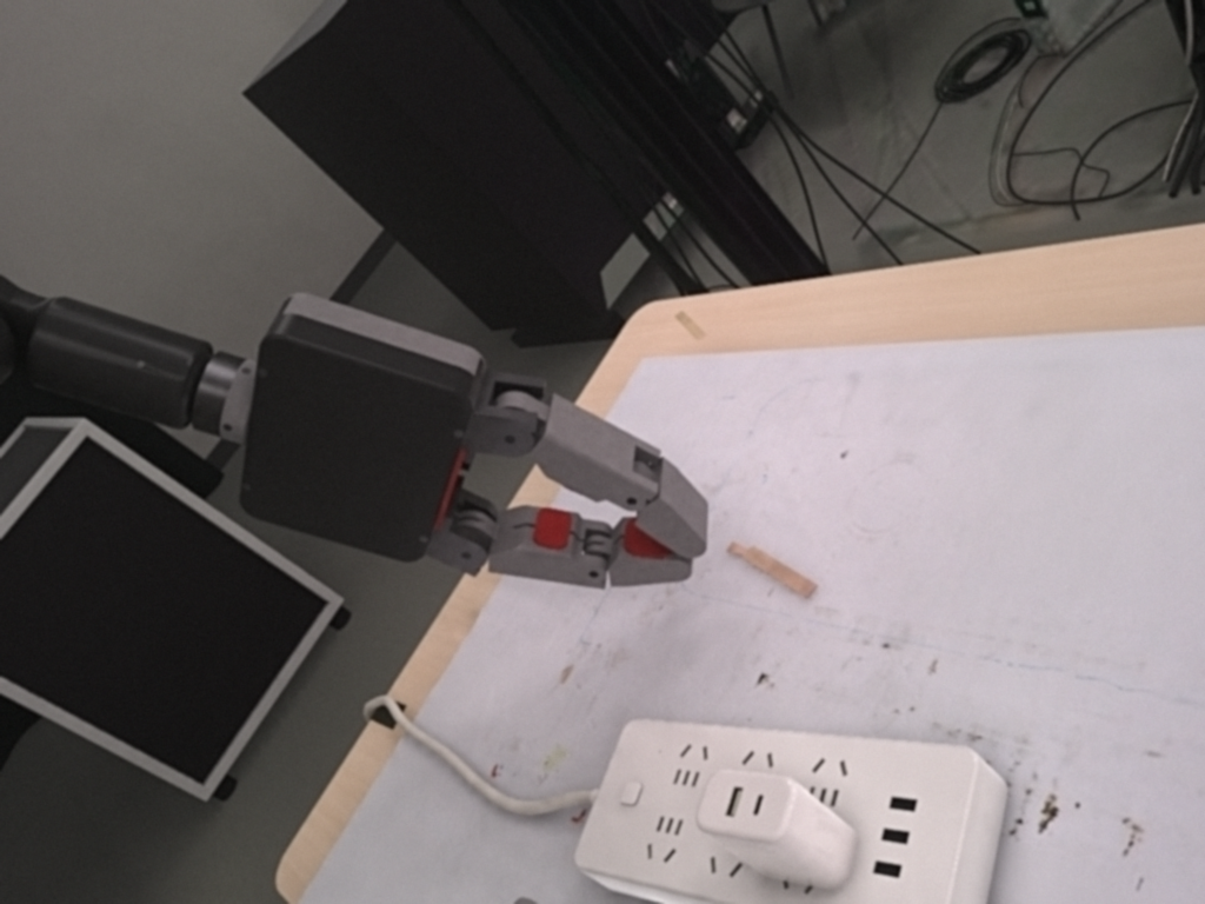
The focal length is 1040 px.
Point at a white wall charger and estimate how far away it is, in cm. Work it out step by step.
Position in the image: (770, 805)
Edges: (708, 778), (848, 877)
Apparent size = √((848 - 708)² + (877 - 778)²) = 171 px
True size ≈ 6.9 cm
Distance = focal length · true size / apparent size = 1040 · 6.9 / 171 = 42.0 cm
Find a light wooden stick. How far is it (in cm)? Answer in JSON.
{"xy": [790, 576], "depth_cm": 61.1}
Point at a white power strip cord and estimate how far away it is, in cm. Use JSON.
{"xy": [460, 769], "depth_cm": 69.4}
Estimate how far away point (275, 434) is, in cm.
56.8
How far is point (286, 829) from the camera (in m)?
2.27
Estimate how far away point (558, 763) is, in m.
0.65
